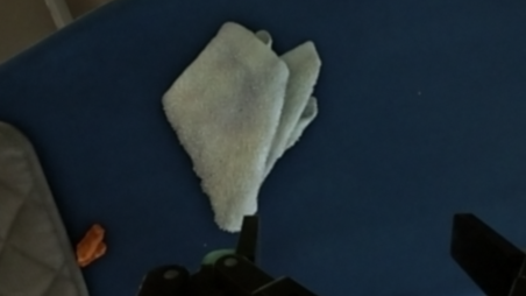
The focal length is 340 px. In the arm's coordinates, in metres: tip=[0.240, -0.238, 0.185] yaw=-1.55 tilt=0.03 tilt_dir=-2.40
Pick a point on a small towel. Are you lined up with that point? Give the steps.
Small towel: pixel (222, 92)
Going straight down, the gripper lands at: (315, 151)
Error right in the picture ≈ -0.074 m
Error up in the picture ≈ 0.054 m
Picture right, in the arm's axes = (cos(yaw), sin(yaw)) = (cos(-1.55), sin(-1.55)) = (0.021, -1.000)
Picture up, in the arm's axes = (-sin(yaw), cos(yaw)) = (1.000, 0.021)
Move = error right * picture right + error up * picture up = -0.074 * (0.021, -1.000) + 0.054 * (1.000, 0.021) = (0.052, 0.075) m
Target = tip + move = (0.240, -0.238) + (0.052, 0.075) = (0.292, -0.163) m
Length of the move = sqrt(0.052^2 + 0.075^2) = 0.091 m
Lined up (within 0.02 m)? 0.091 >= 0.02, so no
